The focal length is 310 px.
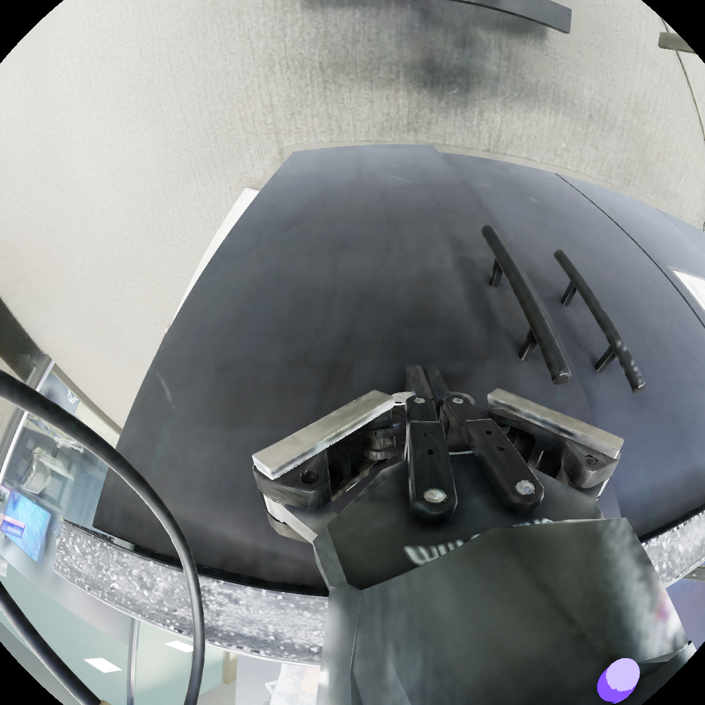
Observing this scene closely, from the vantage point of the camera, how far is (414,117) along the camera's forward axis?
1.944ft

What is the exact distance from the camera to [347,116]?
600 mm

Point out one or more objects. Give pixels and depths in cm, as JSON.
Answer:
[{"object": "cabinet door", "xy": [670, 259], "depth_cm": 33.1}]

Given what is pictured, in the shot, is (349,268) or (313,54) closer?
(349,268)

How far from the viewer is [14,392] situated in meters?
0.03

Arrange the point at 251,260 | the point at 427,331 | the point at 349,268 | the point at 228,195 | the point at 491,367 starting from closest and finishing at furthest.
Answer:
the point at 491,367
the point at 427,331
the point at 349,268
the point at 251,260
the point at 228,195

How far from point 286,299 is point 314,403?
0.328 ft

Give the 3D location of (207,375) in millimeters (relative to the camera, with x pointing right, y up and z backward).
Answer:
(-97, -15, -196)

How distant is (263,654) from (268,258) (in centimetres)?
29.7

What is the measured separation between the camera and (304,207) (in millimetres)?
357

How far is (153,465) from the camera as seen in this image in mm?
153

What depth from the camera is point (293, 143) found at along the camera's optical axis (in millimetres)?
656

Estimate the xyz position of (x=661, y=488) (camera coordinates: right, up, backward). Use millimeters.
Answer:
(211, -93, -125)

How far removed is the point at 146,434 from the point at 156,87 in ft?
2.90

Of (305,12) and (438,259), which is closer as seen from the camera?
(438,259)

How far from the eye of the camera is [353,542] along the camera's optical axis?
0.06m

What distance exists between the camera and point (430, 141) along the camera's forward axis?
637 mm

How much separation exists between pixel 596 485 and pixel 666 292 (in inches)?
16.07
